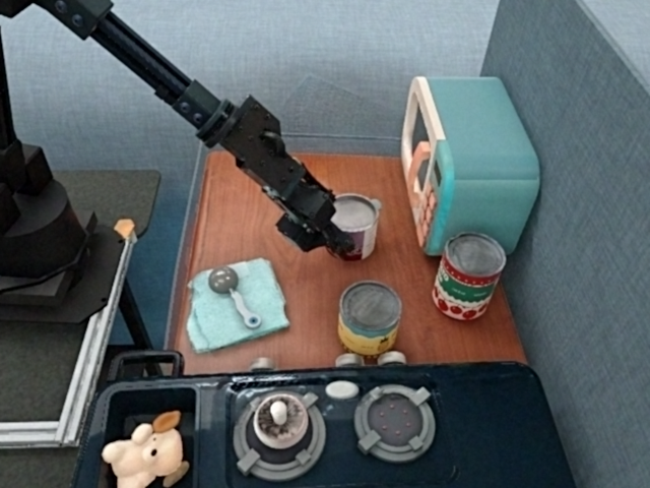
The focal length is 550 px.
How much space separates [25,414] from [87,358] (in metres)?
0.081

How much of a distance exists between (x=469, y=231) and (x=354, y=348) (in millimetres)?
191

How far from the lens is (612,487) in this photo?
1.513 ft

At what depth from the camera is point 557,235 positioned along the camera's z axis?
55.7 centimetres

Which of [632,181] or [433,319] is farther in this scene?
[433,319]

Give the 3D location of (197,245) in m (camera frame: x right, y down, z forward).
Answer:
(-0.162, 0.002, 0.696)

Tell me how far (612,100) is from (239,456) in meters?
0.436

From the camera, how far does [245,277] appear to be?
0.651 meters

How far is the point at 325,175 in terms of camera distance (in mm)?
794

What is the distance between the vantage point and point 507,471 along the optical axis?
0.470m

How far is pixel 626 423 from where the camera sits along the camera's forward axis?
44.2cm

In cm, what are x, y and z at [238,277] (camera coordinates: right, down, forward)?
(-10.1, 3.9, 63.9)

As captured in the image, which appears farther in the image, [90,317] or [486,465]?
[90,317]

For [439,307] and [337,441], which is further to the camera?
[439,307]

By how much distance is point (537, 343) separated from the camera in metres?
0.605

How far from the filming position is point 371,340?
1.847ft

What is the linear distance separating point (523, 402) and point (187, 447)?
12.49 inches

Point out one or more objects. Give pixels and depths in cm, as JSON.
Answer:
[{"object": "pineapple can", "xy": [364, 306], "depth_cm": 57.5}, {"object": "toy", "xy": [144, 465], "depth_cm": 47.3}, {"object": "grey round utensil", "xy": [252, 321], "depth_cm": 60.2}, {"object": "light turquoise folded cloth", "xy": [206, 315], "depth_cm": 61.2}]
